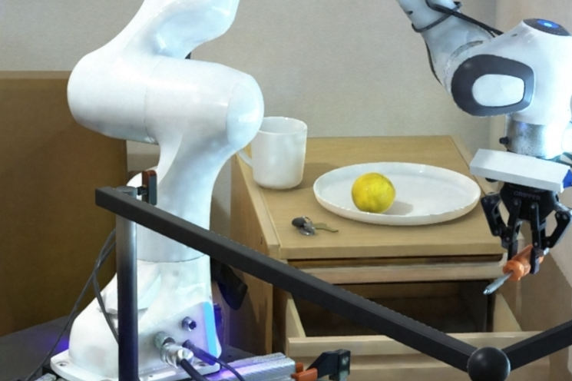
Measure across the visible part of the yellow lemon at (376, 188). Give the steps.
Physical size ≈ 6.6 cm
Edge pixels: (357, 208), (388, 178)
Size in pixels = √((388 − 357)² + (208 − 178)²) = 43 px
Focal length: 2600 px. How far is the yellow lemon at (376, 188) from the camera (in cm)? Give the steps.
Depth = focal length × physical size ÷ size in pixels = 2600 × 6.6 ÷ 43 = 399.1 cm
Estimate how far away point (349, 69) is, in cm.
460.5
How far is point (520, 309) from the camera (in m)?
4.016
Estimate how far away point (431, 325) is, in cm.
411.2
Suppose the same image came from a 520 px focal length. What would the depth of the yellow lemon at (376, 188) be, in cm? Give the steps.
Depth = focal length × physical size ÷ size in pixels = 520 × 6.6 ÷ 43 = 79.8 cm
